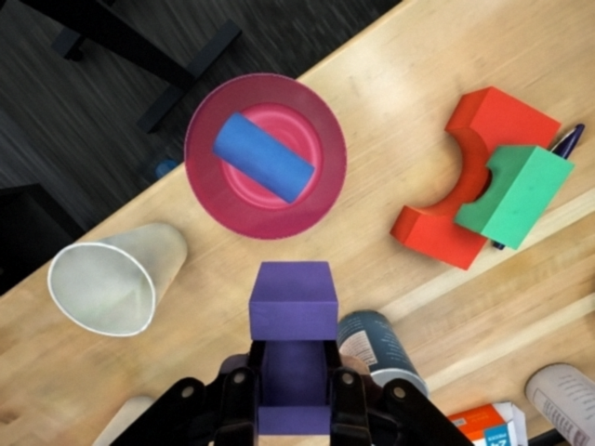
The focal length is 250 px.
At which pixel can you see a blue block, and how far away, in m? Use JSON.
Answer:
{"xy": [286, 177], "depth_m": 0.197}

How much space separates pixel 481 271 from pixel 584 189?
134mm

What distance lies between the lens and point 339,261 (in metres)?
0.287

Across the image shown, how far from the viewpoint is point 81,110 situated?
1150mm

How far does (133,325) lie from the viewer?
0.208 m

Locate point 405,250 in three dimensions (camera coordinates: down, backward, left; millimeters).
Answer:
(31, -286, -122)

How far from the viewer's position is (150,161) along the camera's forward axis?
1222 millimetres

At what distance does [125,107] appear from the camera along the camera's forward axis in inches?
45.30

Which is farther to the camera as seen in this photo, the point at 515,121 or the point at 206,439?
the point at 515,121

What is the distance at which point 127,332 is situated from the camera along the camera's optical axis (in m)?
0.202

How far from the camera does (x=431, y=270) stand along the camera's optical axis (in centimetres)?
29.4

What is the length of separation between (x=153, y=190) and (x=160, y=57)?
75.9cm

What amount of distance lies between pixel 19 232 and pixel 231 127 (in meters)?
1.657

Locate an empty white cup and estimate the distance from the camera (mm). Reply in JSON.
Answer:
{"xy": [126, 280], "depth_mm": 251}

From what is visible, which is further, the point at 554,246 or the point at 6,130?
the point at 6,130

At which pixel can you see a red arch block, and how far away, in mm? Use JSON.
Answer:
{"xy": [482, 109], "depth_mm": 212}

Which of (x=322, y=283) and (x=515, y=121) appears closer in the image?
(x=322, y=283)

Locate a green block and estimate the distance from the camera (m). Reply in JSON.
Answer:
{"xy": [529, 181], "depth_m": 0.192}

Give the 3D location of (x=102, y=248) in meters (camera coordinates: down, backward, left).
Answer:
(0.023, -0.226, 0.174)

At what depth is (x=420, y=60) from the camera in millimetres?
233

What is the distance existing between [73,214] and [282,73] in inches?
49.12
